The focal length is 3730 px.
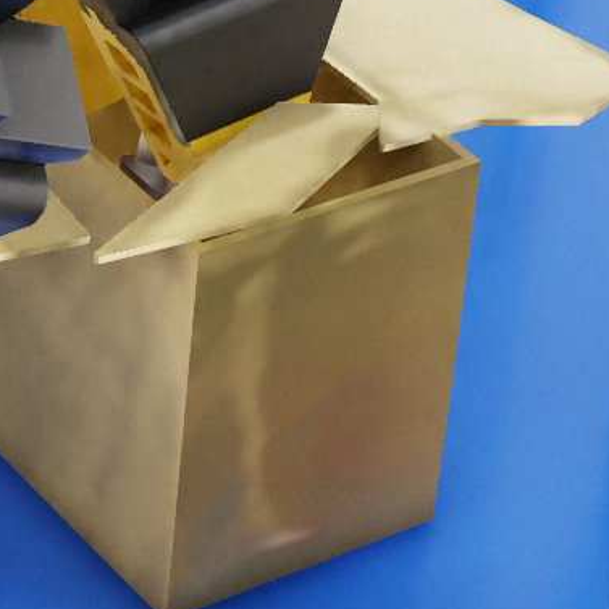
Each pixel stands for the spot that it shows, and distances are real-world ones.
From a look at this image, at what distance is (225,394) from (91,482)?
0.055 metres

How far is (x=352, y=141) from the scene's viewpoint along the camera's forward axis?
85.7 centimetres

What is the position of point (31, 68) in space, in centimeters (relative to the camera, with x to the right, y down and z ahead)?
(-3.9, -3.4, 53.1)

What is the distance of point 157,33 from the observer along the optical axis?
2.733 feet

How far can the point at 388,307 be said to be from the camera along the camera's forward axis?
864 millimetres

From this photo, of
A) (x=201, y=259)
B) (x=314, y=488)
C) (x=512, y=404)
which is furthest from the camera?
(x=512, y=404)

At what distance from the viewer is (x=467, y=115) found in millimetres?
875

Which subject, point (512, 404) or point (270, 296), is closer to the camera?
point (270, 296)

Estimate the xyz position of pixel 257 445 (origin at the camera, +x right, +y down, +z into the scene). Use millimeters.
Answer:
(-11, 32, 861)

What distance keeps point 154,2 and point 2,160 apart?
306mm

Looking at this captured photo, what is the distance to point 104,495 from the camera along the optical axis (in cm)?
88.1

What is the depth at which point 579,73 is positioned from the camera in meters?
0.904

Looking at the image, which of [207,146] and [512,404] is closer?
[207,146]

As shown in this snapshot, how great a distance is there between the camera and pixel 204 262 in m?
0.818

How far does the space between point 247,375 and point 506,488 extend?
0.360ft

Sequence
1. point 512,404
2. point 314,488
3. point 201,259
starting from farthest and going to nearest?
1. point 512,404
2. point 314,488
3. point 201,259

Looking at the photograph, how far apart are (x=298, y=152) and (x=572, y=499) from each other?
13.6 centimetres

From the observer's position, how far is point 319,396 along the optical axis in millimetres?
865

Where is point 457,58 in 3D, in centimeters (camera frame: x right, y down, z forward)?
(3.7, -5.9, 89.6)

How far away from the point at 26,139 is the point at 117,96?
0.398 m

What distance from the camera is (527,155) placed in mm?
1056

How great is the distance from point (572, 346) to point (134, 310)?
178 mm

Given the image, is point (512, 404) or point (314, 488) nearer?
point (314, 488)
